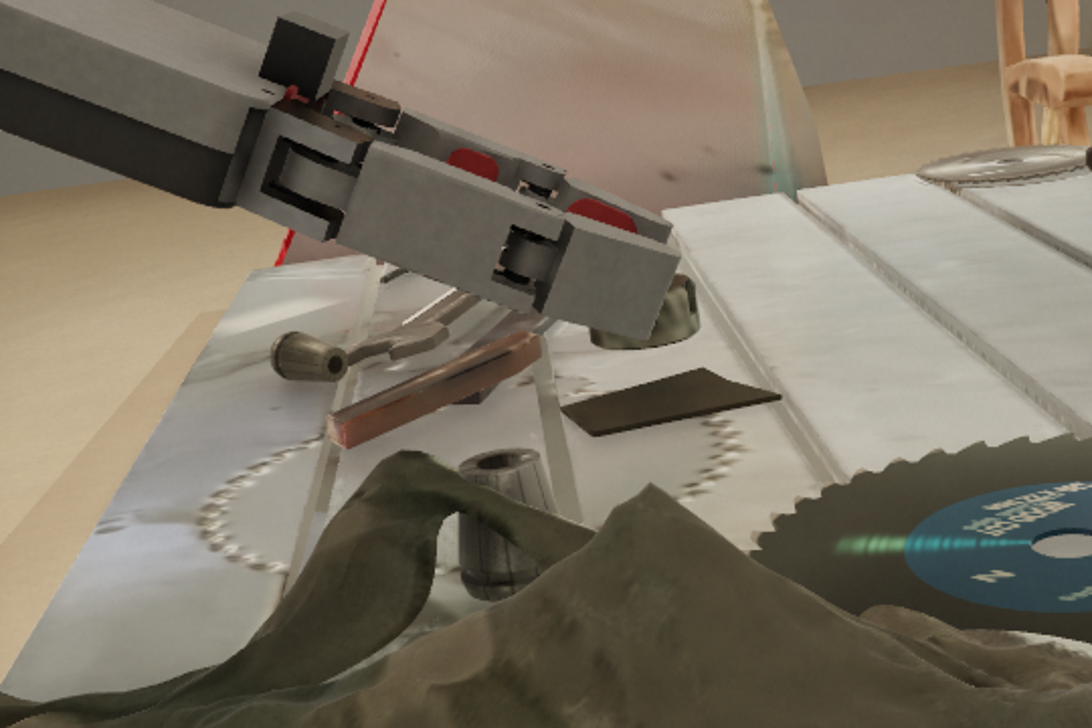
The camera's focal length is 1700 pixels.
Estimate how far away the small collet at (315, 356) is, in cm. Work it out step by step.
True size ≈ 3.8 cm
Endpoints: (269, 356), (347, 356)
Size in pixels = 347 - 269 = 78 px
Depth = focal length * true size / size in pixels = 1700 * 3.8 / 78 = 82.8 cm
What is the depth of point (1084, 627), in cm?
42.6
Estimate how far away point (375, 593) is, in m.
0.458
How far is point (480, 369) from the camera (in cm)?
70.5
